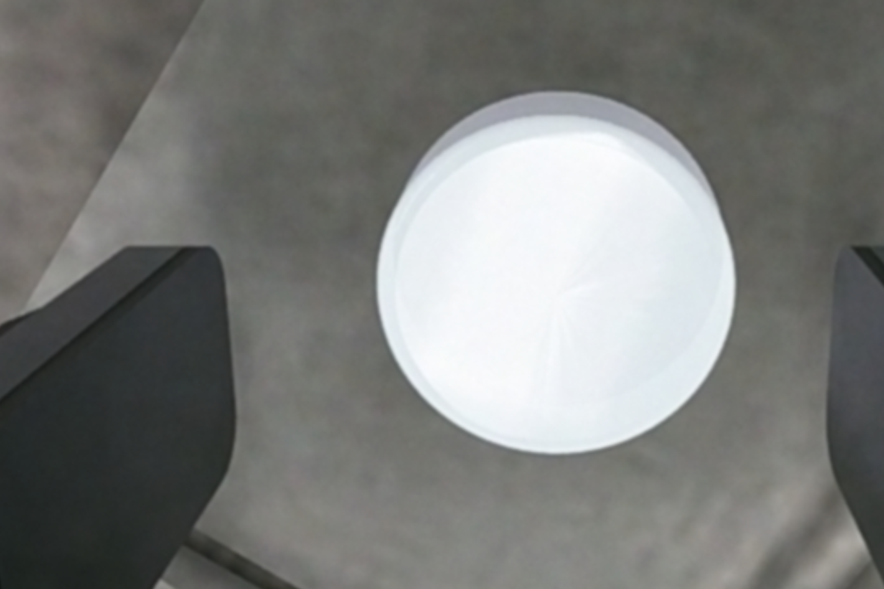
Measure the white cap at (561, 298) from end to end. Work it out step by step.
Physical size ≈ 3.8 cm
Opposite edges: (496, 104), (610, 445)
Size in the image = √((610 − 496)² + (445 − 104)²) = 360 px
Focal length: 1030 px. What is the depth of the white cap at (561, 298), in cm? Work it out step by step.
Depth = focal length × physical size / size in the image = 1030 × 3.8 / 360 = 10.9 cm
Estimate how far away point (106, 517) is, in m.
0.07
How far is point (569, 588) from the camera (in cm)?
12.7
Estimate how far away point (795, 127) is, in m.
0.11
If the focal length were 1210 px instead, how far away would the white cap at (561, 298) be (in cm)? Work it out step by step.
Depth = focal length × physical size / size in the image = 1210 × 3.8 / 360 = 12.8 cm
